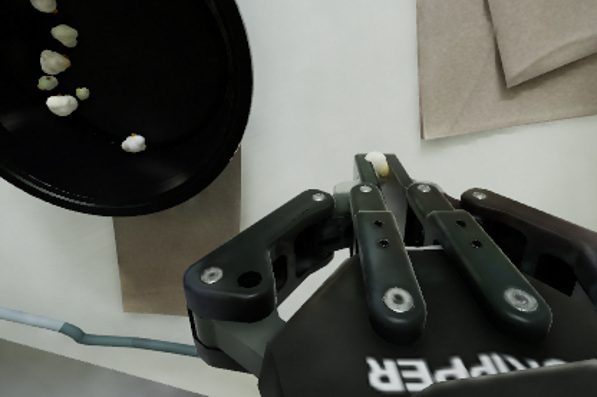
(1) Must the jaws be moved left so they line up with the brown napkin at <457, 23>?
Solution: no
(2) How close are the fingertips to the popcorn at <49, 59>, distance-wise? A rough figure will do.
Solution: approx 22 cm
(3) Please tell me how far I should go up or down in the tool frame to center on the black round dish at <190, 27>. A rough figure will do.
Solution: Approximately 7 cm up.
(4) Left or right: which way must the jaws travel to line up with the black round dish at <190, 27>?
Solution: Left for the black round dish at <190, 27>.
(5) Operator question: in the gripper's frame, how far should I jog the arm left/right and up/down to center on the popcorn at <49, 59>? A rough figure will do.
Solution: The sideways and vertical offset from the gripper's axis to the popcorn at <49, 59> is 20 cm left and 5 cm up.
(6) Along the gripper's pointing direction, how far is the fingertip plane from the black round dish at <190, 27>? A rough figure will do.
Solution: Estimated 7 cm.
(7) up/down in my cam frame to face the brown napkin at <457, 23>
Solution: Go up to aim at the brown napkin at <457, 23>.
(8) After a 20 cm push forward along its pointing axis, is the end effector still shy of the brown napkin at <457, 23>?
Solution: no
